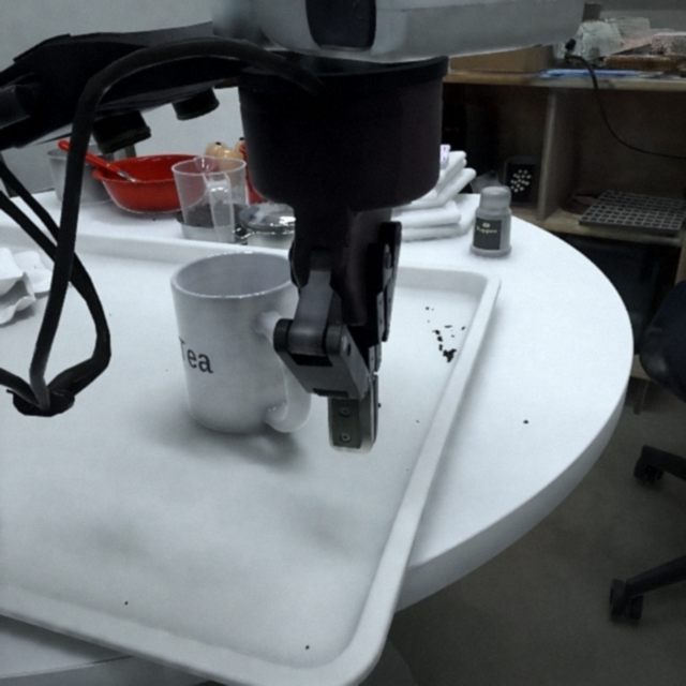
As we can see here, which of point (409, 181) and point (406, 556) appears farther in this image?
point (406, 556)

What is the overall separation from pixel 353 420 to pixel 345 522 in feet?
0.264

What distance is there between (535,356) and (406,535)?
0.846ft

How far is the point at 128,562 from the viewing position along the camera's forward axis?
339 mm

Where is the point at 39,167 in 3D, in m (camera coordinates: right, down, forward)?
(-0.733, -0.422, 1.636)

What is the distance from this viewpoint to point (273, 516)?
0.367 m

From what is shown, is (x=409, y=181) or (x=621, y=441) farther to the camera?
(x=621, y=441)

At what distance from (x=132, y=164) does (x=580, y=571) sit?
1054 millimetres

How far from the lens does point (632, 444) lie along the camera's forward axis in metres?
1.620

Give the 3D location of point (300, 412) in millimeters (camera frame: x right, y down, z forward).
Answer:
(-25, 40, 397)

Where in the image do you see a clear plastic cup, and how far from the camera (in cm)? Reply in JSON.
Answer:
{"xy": [196, 181], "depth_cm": 73.9}

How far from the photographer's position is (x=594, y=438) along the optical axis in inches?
17.04

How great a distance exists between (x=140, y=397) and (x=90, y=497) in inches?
4.25

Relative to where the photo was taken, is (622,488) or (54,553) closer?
(54,553)

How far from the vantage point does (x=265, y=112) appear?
0.757 feet

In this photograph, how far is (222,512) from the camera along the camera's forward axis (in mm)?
370

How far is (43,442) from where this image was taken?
433 mm

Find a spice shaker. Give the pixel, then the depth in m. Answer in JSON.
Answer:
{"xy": [482, 242], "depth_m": 0.723}

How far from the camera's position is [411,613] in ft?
3.913
